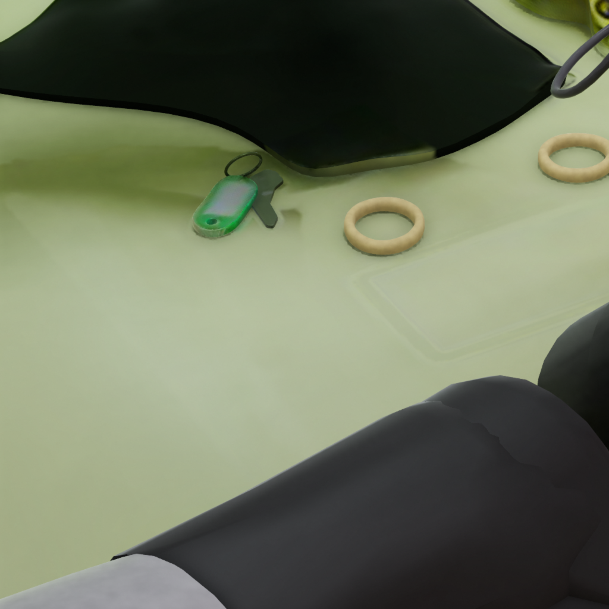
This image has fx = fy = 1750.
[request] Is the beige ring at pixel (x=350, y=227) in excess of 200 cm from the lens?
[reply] No.
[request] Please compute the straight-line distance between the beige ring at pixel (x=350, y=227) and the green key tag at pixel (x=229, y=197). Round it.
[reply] 7 cm.
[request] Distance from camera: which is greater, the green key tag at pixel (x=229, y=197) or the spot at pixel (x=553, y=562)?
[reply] The green key tag at pixel (x=229, y=197).
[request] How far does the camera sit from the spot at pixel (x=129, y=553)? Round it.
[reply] 38 cm.
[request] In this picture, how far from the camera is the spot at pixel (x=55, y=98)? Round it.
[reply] 94 cm.
